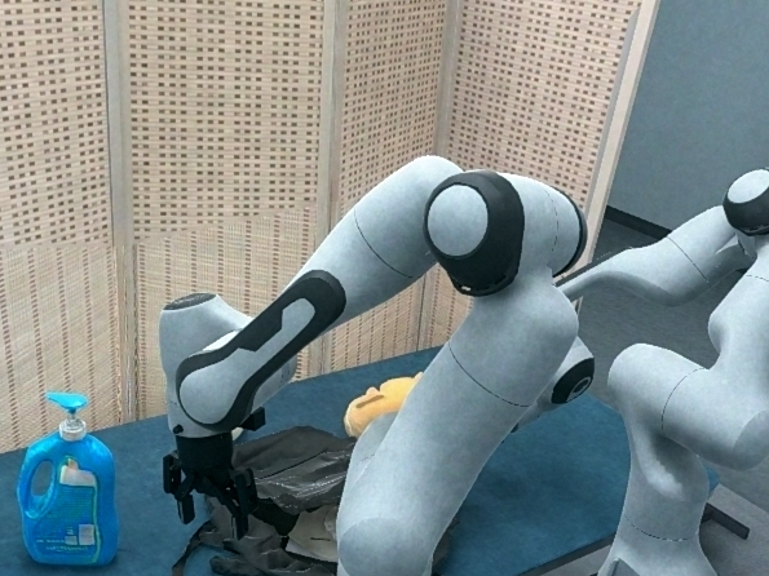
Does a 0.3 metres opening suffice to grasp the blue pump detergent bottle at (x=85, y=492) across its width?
Yes.

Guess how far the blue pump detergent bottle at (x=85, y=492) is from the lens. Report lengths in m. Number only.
1.4

